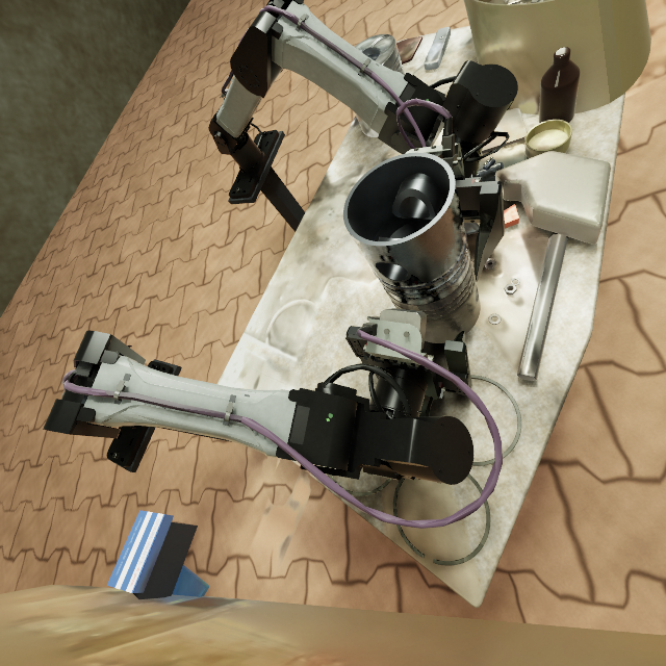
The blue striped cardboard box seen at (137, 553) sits 955 mm from the camera.
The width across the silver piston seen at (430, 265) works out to 103 mm.
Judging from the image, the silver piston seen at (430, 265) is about 154 mm long.
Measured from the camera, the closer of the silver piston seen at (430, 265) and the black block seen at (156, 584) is the silver piston.
